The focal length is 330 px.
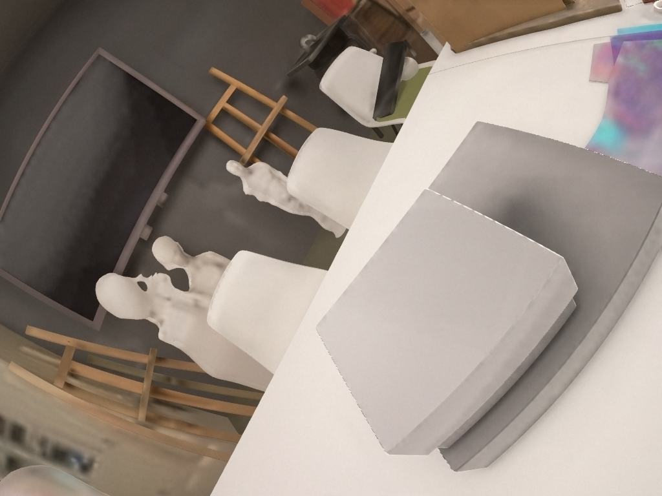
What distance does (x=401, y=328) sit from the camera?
0.315m

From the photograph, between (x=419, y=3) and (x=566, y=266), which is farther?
(x=419, y=3)

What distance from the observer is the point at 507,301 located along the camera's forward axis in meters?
0.241

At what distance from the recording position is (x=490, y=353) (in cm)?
23.2

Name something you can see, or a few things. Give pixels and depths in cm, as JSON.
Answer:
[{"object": "grey box", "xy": [410, 363], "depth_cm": 28.5}]

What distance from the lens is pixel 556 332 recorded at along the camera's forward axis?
11.07 inches

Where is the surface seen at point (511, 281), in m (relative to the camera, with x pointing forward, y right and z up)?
(0.246, 0.148, -0.028)

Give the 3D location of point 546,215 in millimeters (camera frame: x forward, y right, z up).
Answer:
(354, 269, 41)

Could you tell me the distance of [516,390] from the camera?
290 millimetres

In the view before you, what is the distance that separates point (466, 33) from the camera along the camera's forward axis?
773 mm

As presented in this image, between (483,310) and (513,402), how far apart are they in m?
0.130

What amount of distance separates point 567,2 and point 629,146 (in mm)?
504

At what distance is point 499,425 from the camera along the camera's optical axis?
0.283 meters

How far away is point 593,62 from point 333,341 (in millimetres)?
728

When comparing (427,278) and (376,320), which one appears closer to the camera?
(427,278)

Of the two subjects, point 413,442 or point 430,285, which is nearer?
point 413,442

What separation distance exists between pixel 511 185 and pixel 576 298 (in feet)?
0.640

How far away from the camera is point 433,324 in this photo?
0.943 ft
